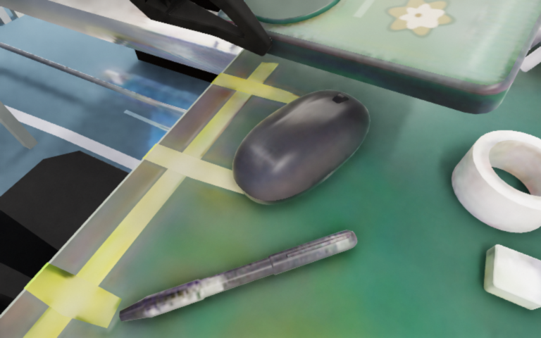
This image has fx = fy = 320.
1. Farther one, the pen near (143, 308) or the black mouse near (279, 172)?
the black mouse
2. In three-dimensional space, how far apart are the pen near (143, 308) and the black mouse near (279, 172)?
94 millimetres
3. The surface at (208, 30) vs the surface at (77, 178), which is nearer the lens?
the surface at (208, 30)
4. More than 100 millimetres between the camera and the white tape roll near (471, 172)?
yep
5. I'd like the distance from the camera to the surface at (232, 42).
191 millimetres
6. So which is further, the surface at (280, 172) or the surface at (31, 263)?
the surface at (31, 263)
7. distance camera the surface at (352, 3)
172 millimetres
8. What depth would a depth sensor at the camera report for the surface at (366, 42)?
154 millimetres
